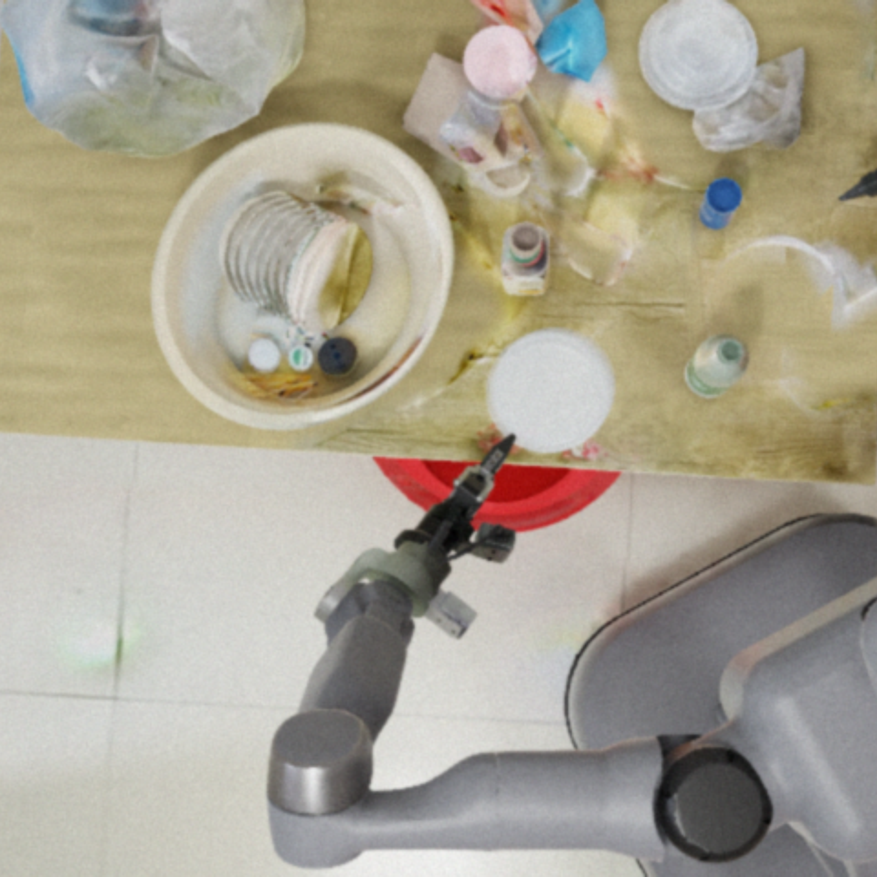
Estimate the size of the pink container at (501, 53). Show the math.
True size ≈ 8.8 cm
Edge pixels: (484, 94), (515, 27)
Size in pixels = √((515 - 484)² + (94 - 27)²) = 74 px
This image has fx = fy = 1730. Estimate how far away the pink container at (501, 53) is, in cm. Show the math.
Depth = focal length × true size / size in pixels = 1730 × 8.8 / 74 = 205.7 cm
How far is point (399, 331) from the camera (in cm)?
209.3
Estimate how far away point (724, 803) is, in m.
1.493
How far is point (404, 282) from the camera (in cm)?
210.0
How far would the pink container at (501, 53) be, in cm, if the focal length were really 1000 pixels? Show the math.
Depth = focal length × true size / size in pixels = 1000 × 8.8 / 74 = 118.9 cm
